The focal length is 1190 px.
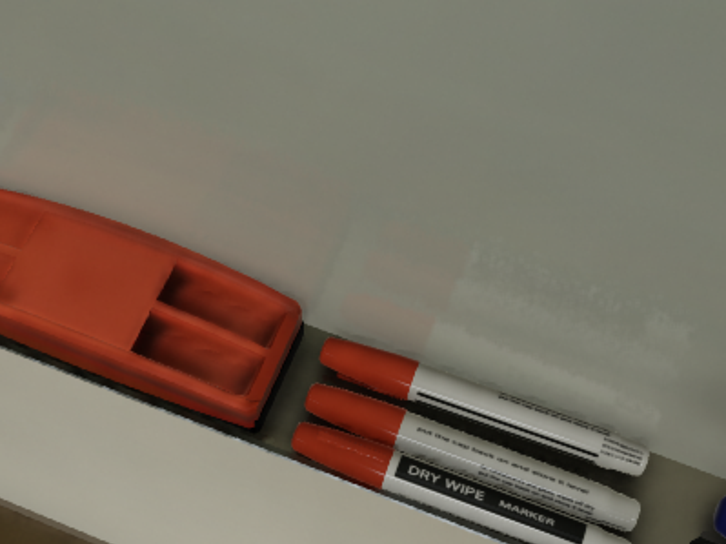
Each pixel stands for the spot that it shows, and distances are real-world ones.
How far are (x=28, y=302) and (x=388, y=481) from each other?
0.159 metres

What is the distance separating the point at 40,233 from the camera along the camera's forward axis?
0.487m

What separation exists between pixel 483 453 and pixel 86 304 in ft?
0.549

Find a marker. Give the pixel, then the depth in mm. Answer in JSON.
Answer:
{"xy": [614, 513], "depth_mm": 462}

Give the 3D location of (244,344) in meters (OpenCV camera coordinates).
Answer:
(-0.047, 0.029, 0.472)

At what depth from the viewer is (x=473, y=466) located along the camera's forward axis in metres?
0.468

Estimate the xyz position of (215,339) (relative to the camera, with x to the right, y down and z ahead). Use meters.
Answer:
(-0.059, 0.027, 0.475)

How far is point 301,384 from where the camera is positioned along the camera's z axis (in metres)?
0.495

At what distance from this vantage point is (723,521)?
1.513ft

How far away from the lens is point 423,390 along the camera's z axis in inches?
18.93

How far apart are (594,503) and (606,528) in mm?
18

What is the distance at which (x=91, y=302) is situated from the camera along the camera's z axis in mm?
471

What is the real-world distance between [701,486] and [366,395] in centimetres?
13.9

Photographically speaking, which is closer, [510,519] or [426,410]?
[510,519]

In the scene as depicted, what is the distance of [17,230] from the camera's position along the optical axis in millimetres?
493

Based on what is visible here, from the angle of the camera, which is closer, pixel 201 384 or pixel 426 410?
pixel 201 384

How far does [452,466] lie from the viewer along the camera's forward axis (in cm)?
47.1

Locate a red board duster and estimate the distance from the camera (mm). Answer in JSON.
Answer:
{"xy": [230, 344], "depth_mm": 474}
